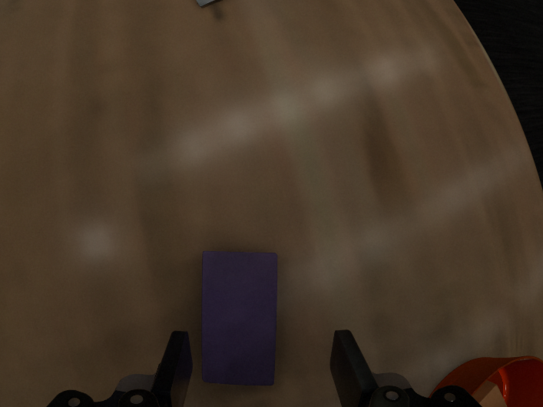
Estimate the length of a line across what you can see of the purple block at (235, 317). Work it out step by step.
Physical size ≈ 3.8 cm
Endpoints: (201, 317), (276, 318)
Size in pixels = √((276 - 201)² + (318 - 317)²) = 75 px
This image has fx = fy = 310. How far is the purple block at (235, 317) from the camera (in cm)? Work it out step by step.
Distance from the camera = focal length × physical size / size in pixels = 310 × 3.8 / 75 = 15.7 cm
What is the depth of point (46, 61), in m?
0.219
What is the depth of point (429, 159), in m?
0.202
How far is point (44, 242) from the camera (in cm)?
19.6
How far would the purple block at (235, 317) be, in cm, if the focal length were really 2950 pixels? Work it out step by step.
Distance from the camera = focal length × physical size / size in pixels = 2950 × 3.8 / 75 = 149.5 cm
